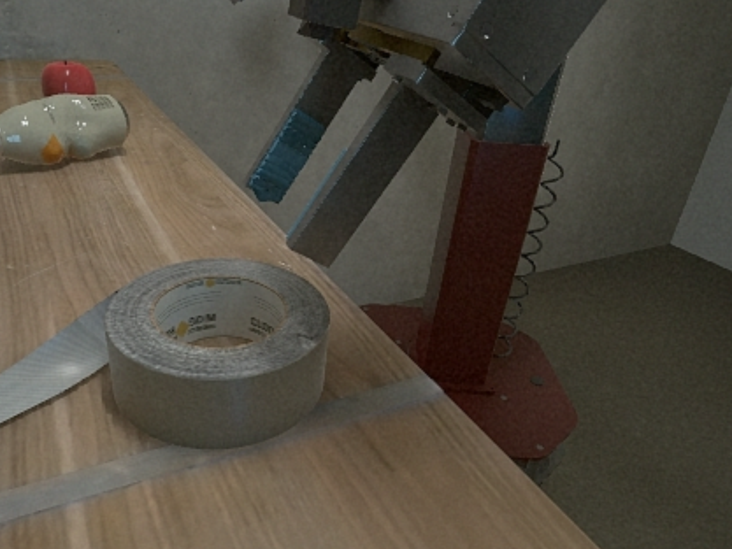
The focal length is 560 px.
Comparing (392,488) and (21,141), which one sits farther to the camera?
(21,141)

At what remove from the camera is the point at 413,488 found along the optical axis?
0.29 meters

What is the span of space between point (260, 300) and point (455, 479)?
15.9 cm

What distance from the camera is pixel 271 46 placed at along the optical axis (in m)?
1.48

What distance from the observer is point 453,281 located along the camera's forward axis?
3.651 ft

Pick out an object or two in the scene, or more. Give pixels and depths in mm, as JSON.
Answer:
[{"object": "bottle", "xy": [74, 123], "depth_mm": 637}, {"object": "grey duct tape roll", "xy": [167, 367], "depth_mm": 274}]

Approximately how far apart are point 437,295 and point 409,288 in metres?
1.01

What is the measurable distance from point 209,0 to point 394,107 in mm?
1335

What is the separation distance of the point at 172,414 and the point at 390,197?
1676 mm

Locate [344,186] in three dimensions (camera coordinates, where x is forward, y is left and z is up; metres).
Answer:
(0.232, 0.009, 0.036)

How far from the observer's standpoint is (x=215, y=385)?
272mm

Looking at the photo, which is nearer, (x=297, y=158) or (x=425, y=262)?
(x=297, y=158)

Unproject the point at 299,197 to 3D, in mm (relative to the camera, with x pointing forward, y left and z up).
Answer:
(1727, 208, 238)

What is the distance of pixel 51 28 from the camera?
119.8 centimetres

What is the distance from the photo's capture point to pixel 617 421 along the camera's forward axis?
1709 mm

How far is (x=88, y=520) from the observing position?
24.8 cm

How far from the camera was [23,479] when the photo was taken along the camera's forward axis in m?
0.26

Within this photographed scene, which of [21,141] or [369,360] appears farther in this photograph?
[21,141]
